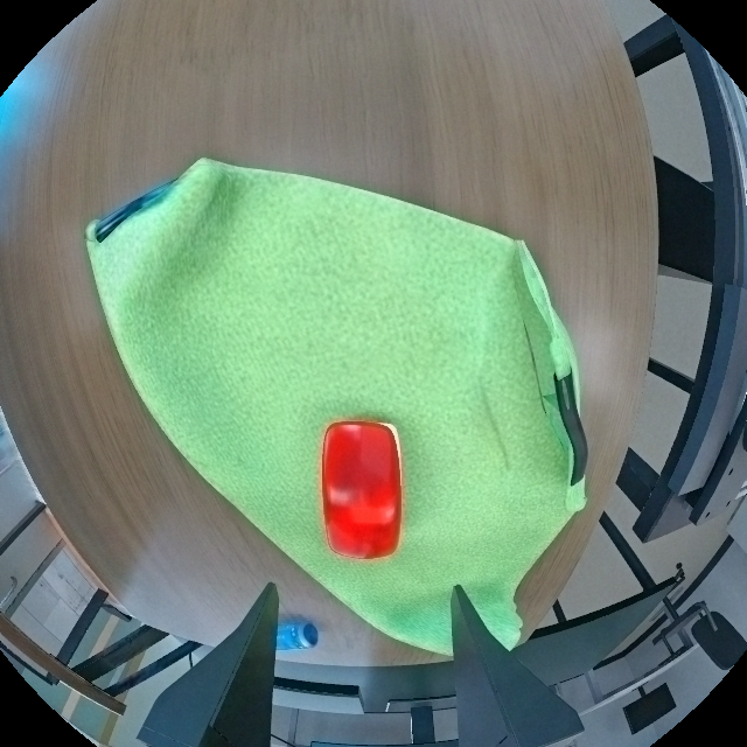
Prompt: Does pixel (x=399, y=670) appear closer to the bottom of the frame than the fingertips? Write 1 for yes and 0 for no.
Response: 1

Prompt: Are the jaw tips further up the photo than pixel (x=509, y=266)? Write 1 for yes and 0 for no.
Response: 0

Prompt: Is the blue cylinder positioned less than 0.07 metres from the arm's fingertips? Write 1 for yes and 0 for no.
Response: 0

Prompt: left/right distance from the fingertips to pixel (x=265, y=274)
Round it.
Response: 0.03 metres left

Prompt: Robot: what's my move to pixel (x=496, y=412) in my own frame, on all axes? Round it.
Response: 0.05 metres right / 0.07 metres up / 0.02 metres forward

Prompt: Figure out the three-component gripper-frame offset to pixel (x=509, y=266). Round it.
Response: 0.05 metres right / 0.13 metres up / 0.01 metres forward

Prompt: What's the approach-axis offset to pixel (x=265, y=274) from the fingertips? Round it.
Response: about 0.01 metres

